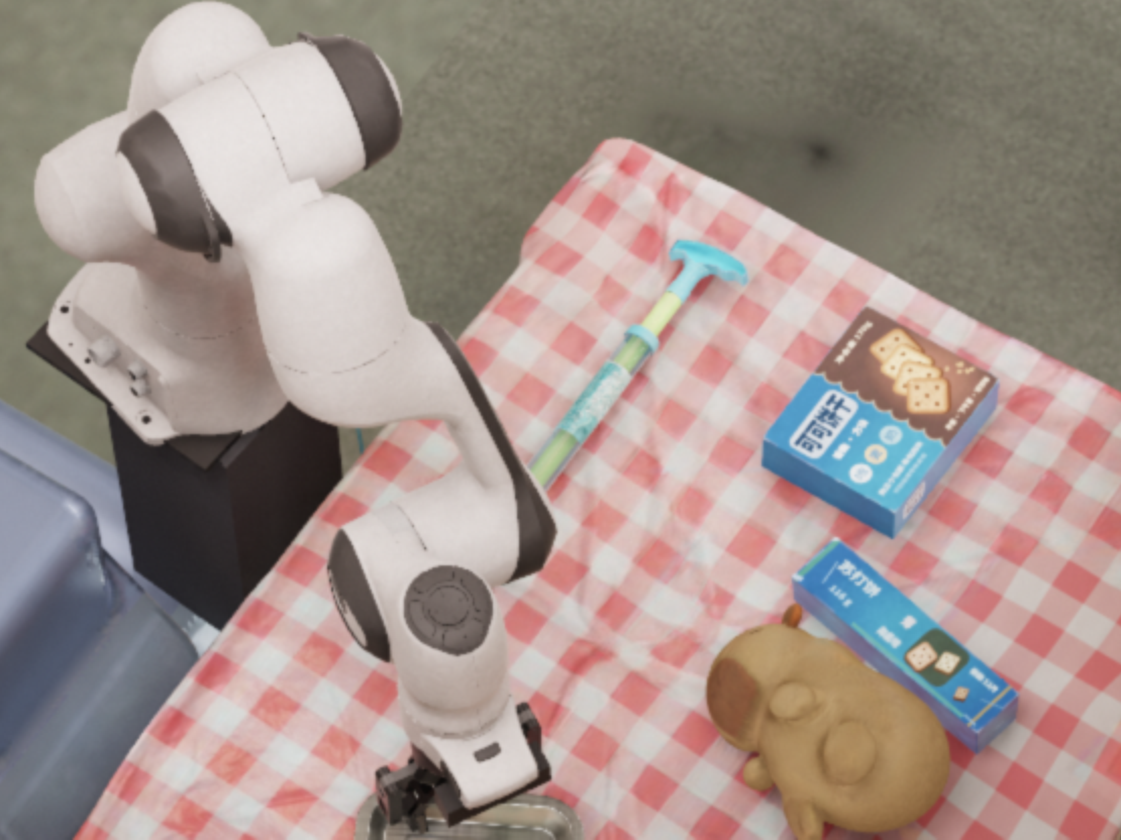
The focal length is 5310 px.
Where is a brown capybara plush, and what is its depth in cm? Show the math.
Position in the image: (851, 774)
Edges: (736, 636), (909, 823)
Size in pixels = √((909 - 736)² + (823 - 636)²) = 255 px
Physical size ≈ 20.7 cm
Distance = focal length × physical size / size in pixels = 5310 × 20.7 / 255 = 431.0 cm
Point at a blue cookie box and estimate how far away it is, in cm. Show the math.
Position in the image: (889, 649)
Edges: (808, 562), (1003, 729)
Size in pixels = √((1003 - 808)² + (729 - 562)²) = 257 px
Physical size ≈ 21.3 cm
Distance = focal length × physical size / size in pixels = 5310 × 21.3 / 257 = 440.1 cm
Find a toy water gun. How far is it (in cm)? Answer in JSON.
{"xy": [608, 388], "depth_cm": 451.3}
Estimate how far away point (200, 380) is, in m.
4.467
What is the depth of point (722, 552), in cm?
446.1
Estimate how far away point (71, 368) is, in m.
4.560
